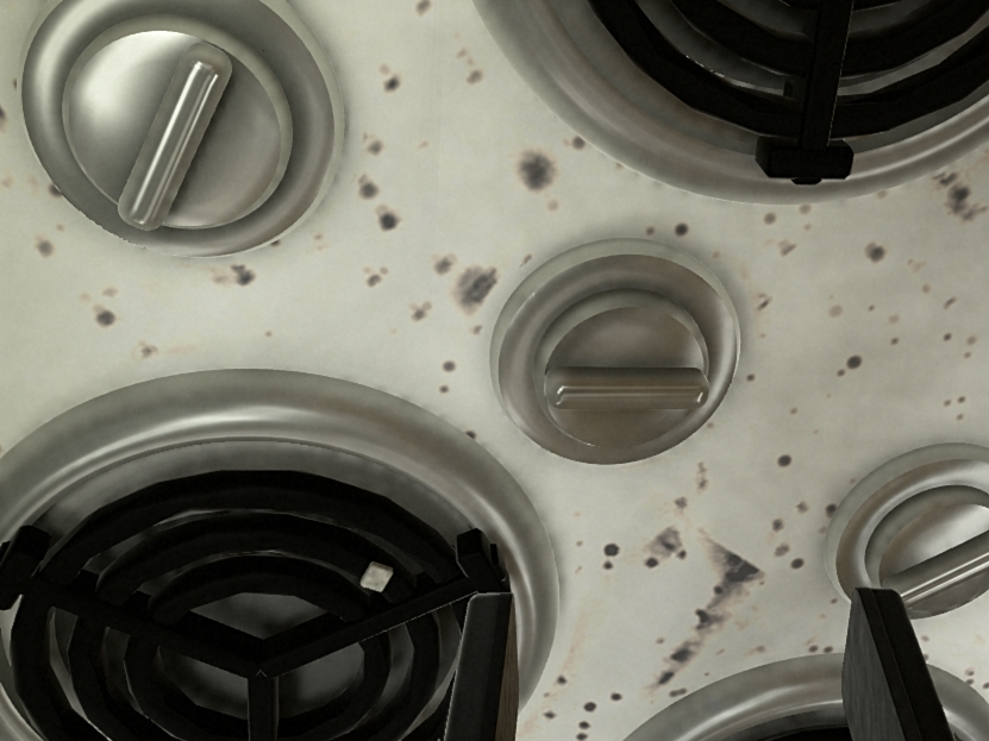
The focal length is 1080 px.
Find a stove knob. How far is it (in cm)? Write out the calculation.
Pixel: (645, 357)
Opposite edges: (489, 351), (739, 351)
Size in the image = 739 - 489 = 250 px
Real size: about 5.2 cm
Depth = focal length * real size / size in the image = 1080 * 5.2 / 250 = 22.5 cm
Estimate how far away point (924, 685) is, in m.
0.136
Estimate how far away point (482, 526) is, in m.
0.233
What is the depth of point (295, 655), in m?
0.233
